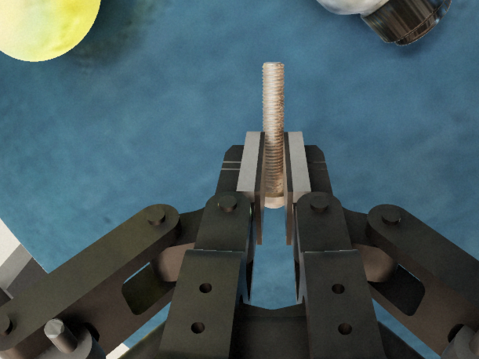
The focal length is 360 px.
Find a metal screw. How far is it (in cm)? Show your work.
Position in the image: (270, 108)
Edges: (273, 62), (273, 208)
Size in pixels = 208 − 62 = 146 px
Actual size ≈ 5.3 cm
Depth = focal length × actual size ÷ size in pixels = 360 × 5.3 ÷ 146 = 13.1 cm
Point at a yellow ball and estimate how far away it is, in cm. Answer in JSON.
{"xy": [23, 10], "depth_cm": 11.9}
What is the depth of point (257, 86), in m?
0.192
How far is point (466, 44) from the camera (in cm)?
17.2
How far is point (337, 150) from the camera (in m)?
0.203
